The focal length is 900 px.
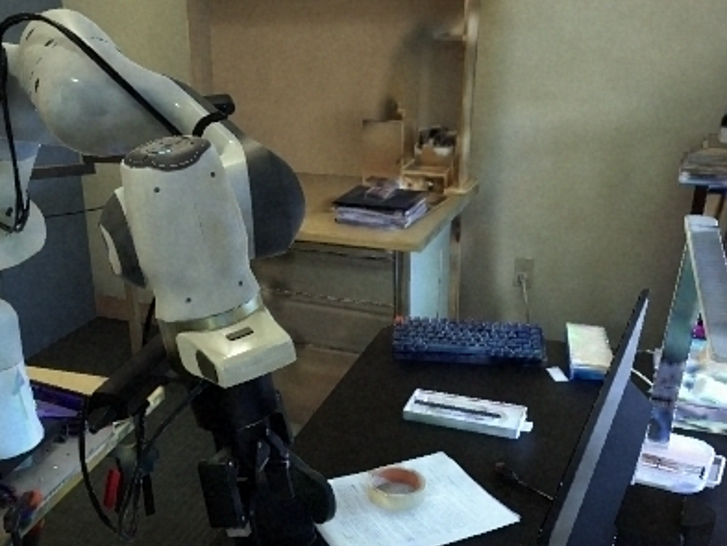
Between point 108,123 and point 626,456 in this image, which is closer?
point 108,123

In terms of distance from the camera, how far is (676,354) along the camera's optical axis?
1.482 metres

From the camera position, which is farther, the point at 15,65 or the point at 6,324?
the point at 6,324

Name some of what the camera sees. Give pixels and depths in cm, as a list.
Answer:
- dark blue keyboard (480, 335): 191.9 cm
- tape roll (398, 500): 133.7 cm
- black computer monitor (587, 528): 85.7 cm
- white flat box (489, 424): 158.2 cm

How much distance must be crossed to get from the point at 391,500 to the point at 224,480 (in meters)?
0.685

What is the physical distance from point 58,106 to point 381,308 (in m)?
1.897

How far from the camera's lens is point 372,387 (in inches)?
69.05

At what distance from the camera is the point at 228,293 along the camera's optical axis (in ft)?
2.276

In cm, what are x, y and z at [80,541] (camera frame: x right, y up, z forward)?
(-79.7, -75.4, 241.5)

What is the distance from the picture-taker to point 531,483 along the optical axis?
143.8 cm

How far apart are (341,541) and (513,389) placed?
0.605 metres

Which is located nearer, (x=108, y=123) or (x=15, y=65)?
(x=108, y=123)

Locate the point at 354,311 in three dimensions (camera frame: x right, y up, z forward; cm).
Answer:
(-3.2, -12.2, 276.8)

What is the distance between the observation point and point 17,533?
3.987 feet

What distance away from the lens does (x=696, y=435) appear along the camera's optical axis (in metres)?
1.602

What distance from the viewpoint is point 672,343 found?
1473mm

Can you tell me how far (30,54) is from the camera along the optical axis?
93.2 cm

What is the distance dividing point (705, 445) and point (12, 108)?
1210mm
